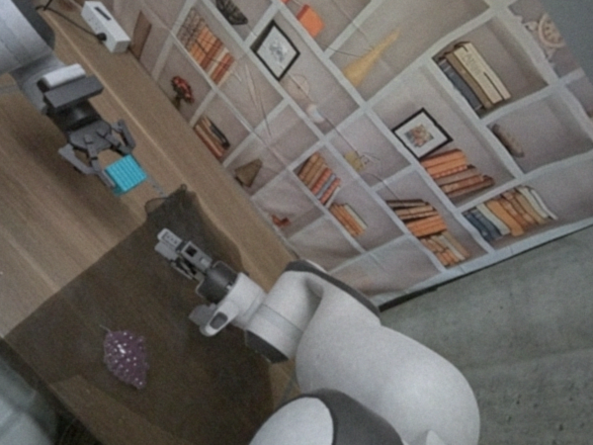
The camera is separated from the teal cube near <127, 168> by 61.2 centimetres.
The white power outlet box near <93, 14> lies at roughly 94.1 centimetres from the camera.
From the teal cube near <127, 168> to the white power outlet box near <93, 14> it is 67.5 centimetres.
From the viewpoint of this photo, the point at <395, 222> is 99.8 centimetres away.
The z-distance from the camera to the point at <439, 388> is 23.9 centimetres.
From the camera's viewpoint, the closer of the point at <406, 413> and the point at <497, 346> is the point at <406, 413>.
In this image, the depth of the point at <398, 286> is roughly 111.1 centimetres.
